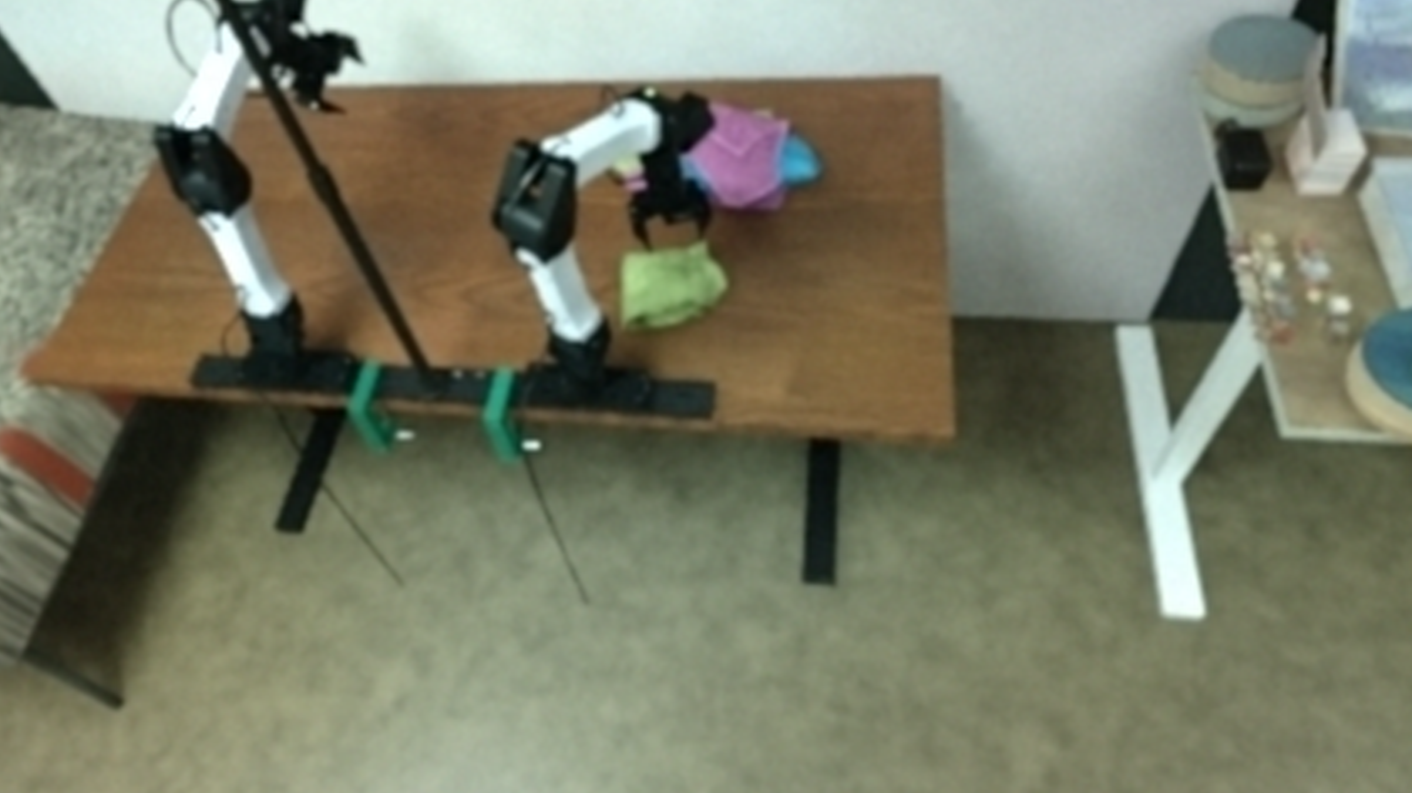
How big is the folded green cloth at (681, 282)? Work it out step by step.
Real span ≈ 17.0 cm
Edges: (622, 293), (722, 275)
Span in the image = sqrt((722 - 622)^2 + (293 - 275)^2) = 102 px
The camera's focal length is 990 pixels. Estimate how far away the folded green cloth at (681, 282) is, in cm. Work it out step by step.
Distance = focal length * real span / span in the image = 990 * 17.0 / 102 = 165.0 cm
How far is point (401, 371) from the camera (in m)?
1.651
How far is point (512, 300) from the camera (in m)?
1.728
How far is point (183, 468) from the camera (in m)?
2.559
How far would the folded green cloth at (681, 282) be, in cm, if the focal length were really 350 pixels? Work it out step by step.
Distance = focal length * real span / span in the image = 350 * 17.0 / 102 = 58.3 cm
